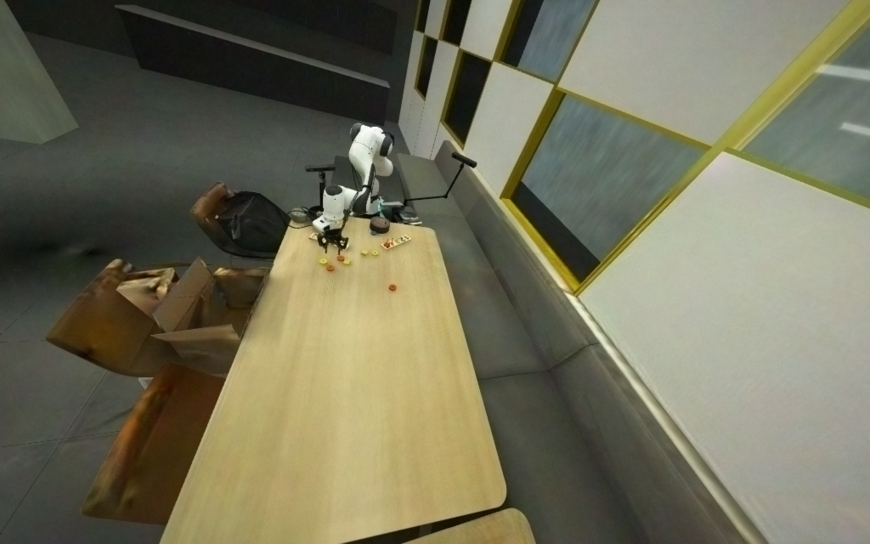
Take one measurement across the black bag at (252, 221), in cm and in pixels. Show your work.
Real size ≈ 38.1 cm
Opposite edges: (239, 248), (265, 197)
Apparent size = √((265 - 239)² + (248 - 197)²) = 57 px
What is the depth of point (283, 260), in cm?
126.3
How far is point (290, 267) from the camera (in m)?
1.245
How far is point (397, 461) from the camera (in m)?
0.811
